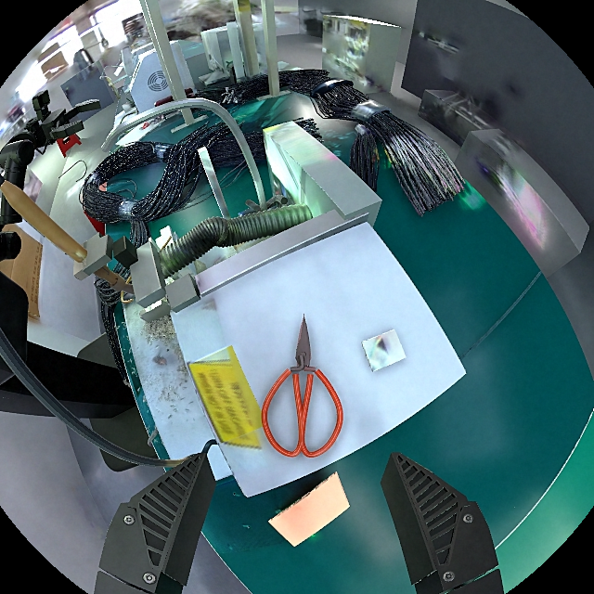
Depth reading at the small carton located at (320, 513)? Reply in plain English.
The camera sees the small carton located at (320, 513) at a depth of 0.192 m.
Depth reading at the small whitish rectangle located at (381, 353)? Reply in plain English.
The camera sees the small whitish rectangle located at (381, 353) at a depth of 0.205 m.
Depth reading at the soldering iron station located at (153, 281)? Reply in plain English.
The camera sees the soldering iron station located at (153, 281) at a depth of 0.223 m.
Depth reading at the loose black cables located at (239, 94)? Reply in plain English.
The camera sees the loose black cables located at (239, 94) at a depth of 0.677 m.
Depth reading at the orange handled shears located at (305, 353)? Reply in plain English.
The camera sees the orange handled shears located at (305, 353) at a depth of 0.203 m.
Depth reading at the curved light grey tube located at (173, 106)? Reply in plain English.
The camera sees the curved light grey tube located at (173, 106) at a depth of 0.142 m.
I wonder if the surface at (462, 324) is further away from the camera than the surface at (168, 261). (yes/no)
Yes
How far into the scene is the surface at (198, 216), counting from the camera? Reply in plain English.
The camera sees the surface at (198, 216) at a depth of 0.486 m.
